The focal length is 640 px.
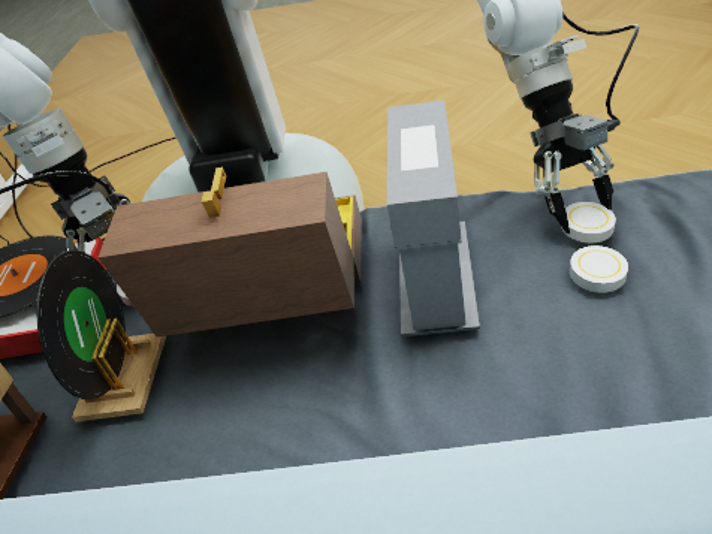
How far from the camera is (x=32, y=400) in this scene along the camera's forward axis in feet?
2.79

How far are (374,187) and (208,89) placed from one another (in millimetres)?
636

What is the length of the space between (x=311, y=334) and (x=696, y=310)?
47.9 cm

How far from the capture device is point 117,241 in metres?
0.73

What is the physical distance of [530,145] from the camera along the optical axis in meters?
1.79

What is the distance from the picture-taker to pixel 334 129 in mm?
2061

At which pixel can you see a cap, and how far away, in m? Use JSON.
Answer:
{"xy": [585, 222], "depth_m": 0.867}

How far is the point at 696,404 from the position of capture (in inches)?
26.29

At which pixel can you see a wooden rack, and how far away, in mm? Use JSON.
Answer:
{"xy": [138, 391], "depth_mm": 802}

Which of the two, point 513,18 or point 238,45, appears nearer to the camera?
point 513,18

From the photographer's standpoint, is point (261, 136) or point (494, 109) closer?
point (261, 136)

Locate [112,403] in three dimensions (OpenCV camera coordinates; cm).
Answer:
(-29.1, 16.4, 79.6)

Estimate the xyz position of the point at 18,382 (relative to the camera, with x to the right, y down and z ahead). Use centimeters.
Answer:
(-44.2, 15.2, 87.8)

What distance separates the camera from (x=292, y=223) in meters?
0.69

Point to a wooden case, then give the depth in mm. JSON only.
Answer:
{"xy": [145, 247], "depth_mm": 712}

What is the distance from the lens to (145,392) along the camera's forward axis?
0.80 m

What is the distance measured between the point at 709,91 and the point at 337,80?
4.044 feet

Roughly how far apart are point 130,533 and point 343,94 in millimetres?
2048

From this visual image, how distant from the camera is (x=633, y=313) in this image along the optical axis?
2.534 ft

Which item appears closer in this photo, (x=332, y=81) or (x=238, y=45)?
(x=238, y=45)

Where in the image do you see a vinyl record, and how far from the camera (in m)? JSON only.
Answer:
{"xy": [60, 314], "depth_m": 0.729}
